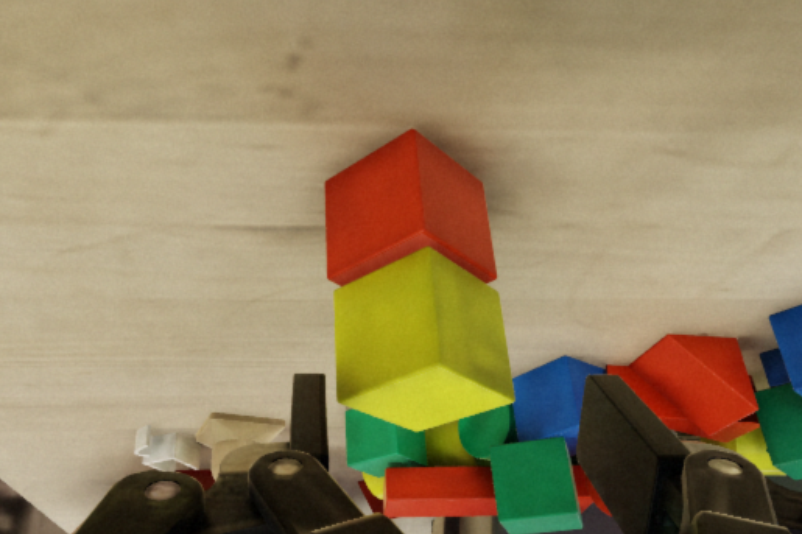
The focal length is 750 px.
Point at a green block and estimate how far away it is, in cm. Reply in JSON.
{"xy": [550, 497], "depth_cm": 27.6}
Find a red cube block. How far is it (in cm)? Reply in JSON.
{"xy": [374, 214], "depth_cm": 17.3}
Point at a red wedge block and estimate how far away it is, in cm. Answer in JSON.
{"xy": [706, 372], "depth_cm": 27.5}
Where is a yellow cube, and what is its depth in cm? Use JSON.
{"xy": [444, 352], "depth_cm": 15.3}
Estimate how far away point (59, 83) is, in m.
0.160
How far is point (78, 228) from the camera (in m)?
0.207
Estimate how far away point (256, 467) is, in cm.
11.7
